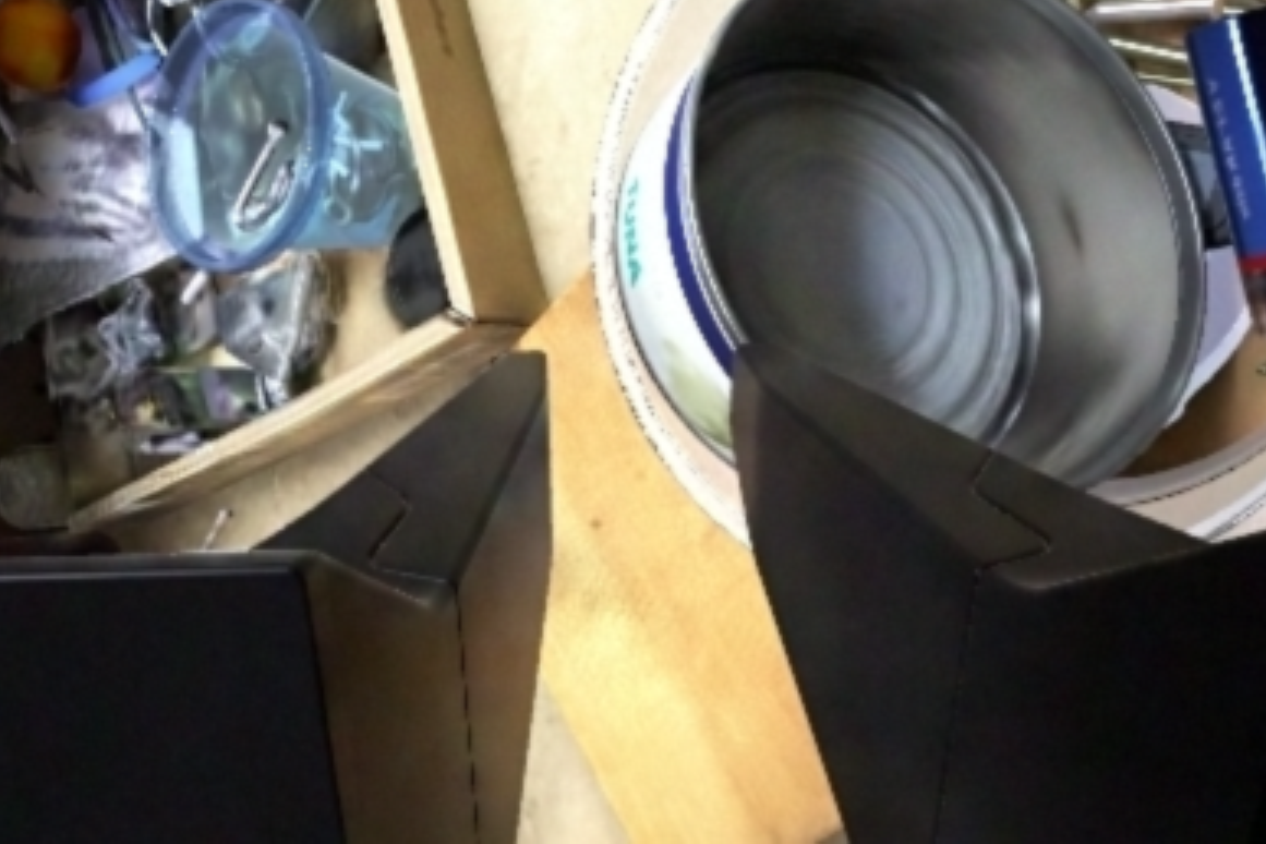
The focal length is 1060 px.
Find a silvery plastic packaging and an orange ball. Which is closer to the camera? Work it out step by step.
Silvery plastic packaging: at (89, 204), depth ~ 41.7 cm
Orange ball: at (44, 31), depth ~ 46.1 cm
Compare the depths: 41.7 < 46.1
Answer: silvery plastic packaging
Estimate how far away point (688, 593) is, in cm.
25.0
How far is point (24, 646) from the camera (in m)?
0.037
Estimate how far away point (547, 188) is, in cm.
31.1
